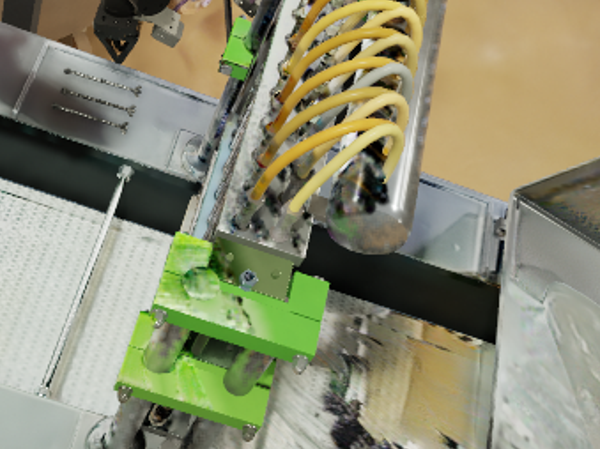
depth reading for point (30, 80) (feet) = 5.6
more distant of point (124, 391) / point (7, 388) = point (7, 388)
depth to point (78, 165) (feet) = 5.7
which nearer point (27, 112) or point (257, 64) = point (257, 64)
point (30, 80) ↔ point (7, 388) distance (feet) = 1.7
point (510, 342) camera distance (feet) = 5.5
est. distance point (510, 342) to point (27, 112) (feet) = 2.8
